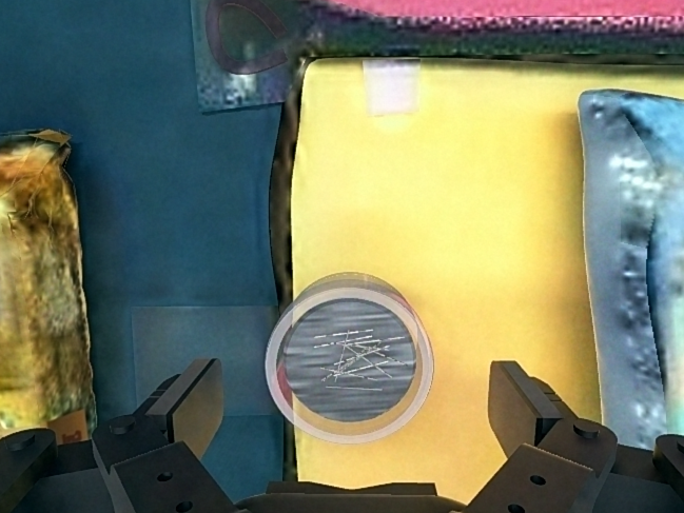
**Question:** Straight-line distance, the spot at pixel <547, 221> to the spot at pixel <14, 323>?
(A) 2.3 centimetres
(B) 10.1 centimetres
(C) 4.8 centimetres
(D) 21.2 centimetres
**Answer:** (D)

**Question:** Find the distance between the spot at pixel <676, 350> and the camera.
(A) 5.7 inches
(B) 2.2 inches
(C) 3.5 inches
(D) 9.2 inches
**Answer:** (A)

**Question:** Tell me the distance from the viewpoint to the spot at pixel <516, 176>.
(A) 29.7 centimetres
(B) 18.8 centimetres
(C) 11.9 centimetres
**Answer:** (B)

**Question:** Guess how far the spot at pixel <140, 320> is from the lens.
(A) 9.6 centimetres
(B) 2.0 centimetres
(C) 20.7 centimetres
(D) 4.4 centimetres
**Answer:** (C)

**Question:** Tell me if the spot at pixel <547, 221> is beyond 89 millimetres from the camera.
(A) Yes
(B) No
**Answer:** (A)

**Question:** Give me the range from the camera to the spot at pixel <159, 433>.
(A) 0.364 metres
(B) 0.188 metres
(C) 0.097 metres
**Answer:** (C)

